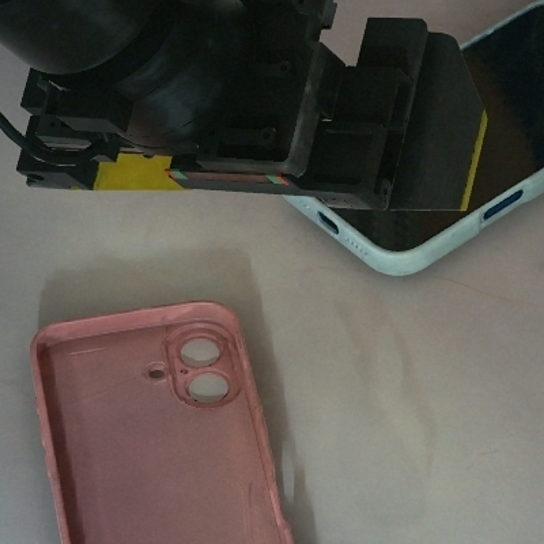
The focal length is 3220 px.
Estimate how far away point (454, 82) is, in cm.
102.5
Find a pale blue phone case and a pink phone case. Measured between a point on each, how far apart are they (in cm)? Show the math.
Pale blue phone case: at (476, 221), depth ≈ 117.7 cm
Pink phone case: at (104, 442), depth ≈ 110.8 cm
Gap in the image plane ≈ 15.1 cm
Depth gap = 117.7 - 110.8 = 6.9 cm
Straight-line distance = √(gap in the image plane² + depth gap²) = √(15.1² + 6.9²) = 16.6 cm
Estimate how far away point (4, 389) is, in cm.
113.0
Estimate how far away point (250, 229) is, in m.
1.188
